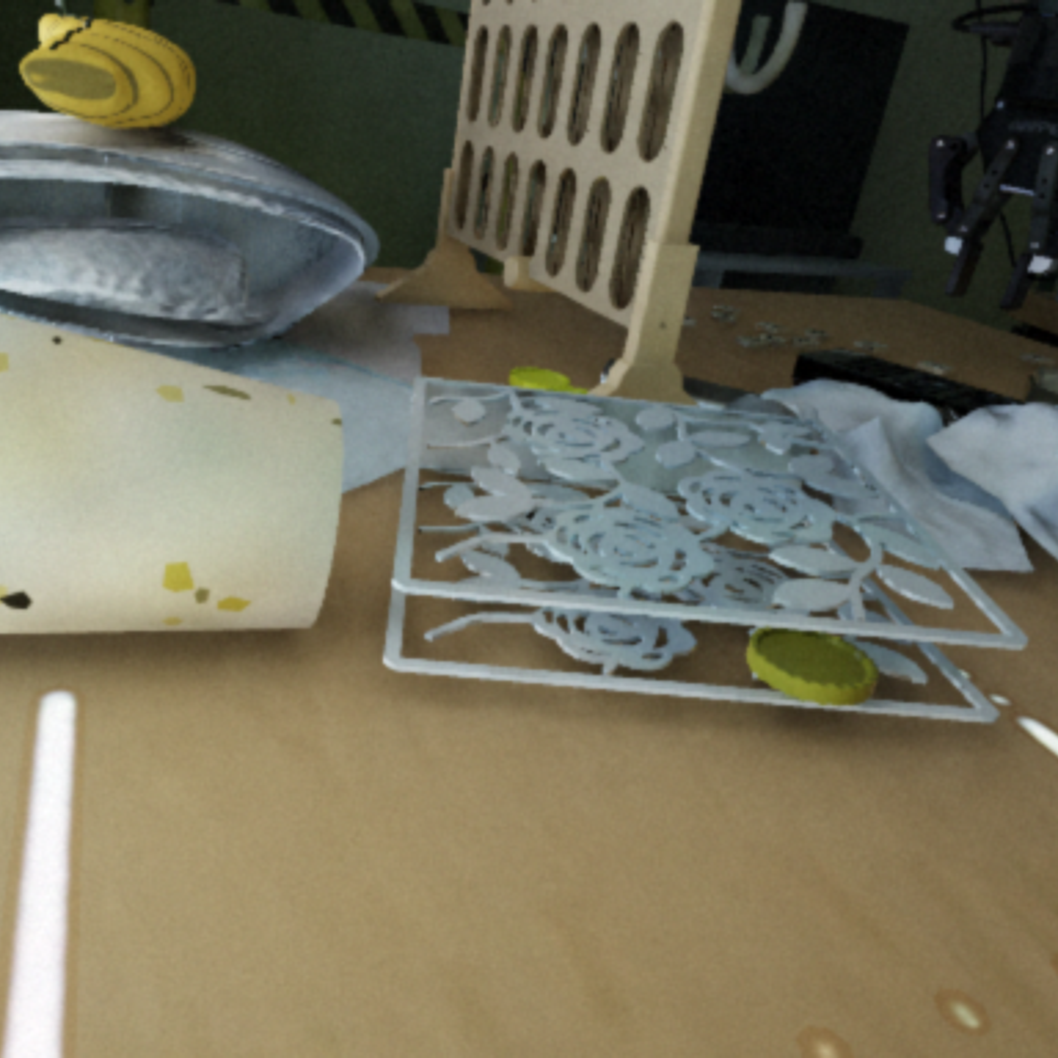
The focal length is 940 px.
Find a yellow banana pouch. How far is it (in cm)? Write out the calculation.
Pixel: (106, 89)
Endpoints: (38, 47), (189, 102)
Size in pixels = sqrt((189 - 38)**2 + (102 - 47)**2) = 161 px
Physical size ~ 7.8 cm
Depth = focal length * physical size / size in pixels = 940 * 7.8 / 161 = 45.5 cm
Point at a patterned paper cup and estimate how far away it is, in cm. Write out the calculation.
Pixel: (150, 508)
Endpoints: (56, 328), (56, 633)
Size in pixels = 633 - 328 = 305 px
Physical size ~ 6.9 cm
Depth = focal length * physical size / size in pixels = 940 * 6.9 / 305 = 21.3 cm
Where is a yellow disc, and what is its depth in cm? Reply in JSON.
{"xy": [836, 670], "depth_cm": 23.9}
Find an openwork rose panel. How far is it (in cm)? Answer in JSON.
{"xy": [480, 433], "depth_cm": 36.1}
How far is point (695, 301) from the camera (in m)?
0.793
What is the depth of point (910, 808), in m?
0.217
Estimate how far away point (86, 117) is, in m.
0.442
